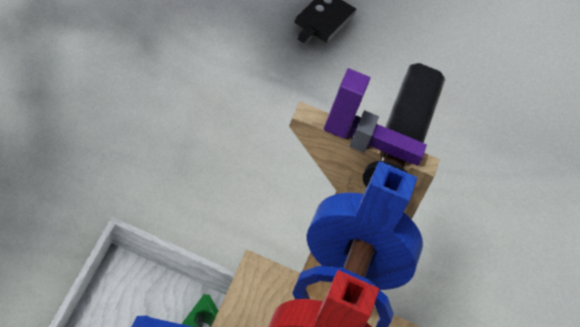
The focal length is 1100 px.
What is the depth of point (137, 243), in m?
0.667
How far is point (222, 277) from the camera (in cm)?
65.3
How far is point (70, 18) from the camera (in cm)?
82.3
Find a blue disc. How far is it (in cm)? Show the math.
Location: (379, 219)
Endpoints: (321, 201), (423, 242)
Size in the image = sqrt((423 - 321)**2 + (242 - 201)**2) = 110 px
Actual size ~ 4.9 cm
Depth = focal length * actual size / size in the image = 1100 * 4.9 / 110 = 49.0 cm
